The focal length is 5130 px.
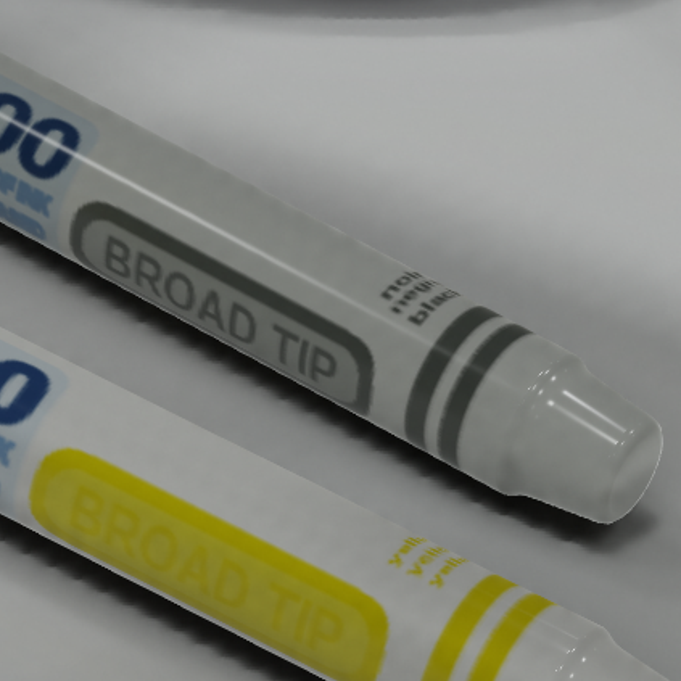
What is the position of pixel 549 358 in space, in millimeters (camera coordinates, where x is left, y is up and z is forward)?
(-19, -2, 461)

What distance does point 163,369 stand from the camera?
0.474 metres

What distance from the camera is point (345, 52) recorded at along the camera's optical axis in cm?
54.4

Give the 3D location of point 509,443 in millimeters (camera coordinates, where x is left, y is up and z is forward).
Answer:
(-15, -9, 459)

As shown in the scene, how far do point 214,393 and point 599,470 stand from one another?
38mm

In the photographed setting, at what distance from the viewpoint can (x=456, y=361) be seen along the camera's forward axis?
0.462 metres

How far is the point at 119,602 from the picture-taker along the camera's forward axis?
436mm

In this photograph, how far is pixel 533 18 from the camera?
1.850 feet

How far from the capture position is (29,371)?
437mm

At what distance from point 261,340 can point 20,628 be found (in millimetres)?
53

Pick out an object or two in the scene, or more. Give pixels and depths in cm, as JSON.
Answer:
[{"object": "yellow marker", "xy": [266, 541], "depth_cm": 42.6}]

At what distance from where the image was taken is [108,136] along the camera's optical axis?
0.480 meters

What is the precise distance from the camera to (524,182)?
0.527 metres

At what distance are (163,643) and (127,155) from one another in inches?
2.50
